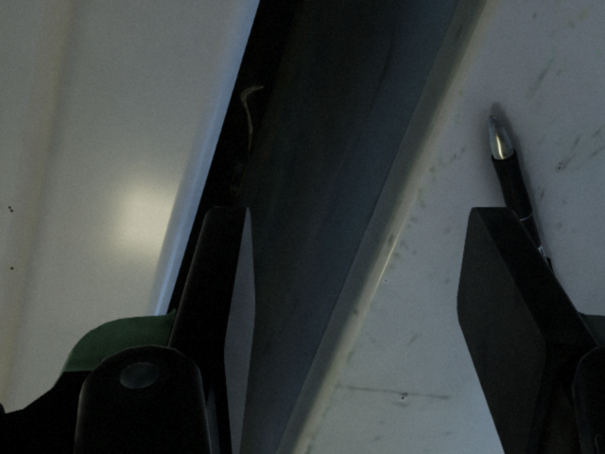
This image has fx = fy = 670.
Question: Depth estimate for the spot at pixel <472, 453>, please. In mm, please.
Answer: The distance between the lens and the spot at pixel <472, 453> is 391 millimetres.

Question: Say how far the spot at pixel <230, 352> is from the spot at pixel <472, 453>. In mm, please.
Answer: The direct distance between the spot at pixel <230, 352> and the spot at pixel <472, 453> works out to 350 millimetres.

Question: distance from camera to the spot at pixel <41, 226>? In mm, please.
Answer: The z-distance from the camera to the spot at pixel <41, 226> is 220 millimetres.

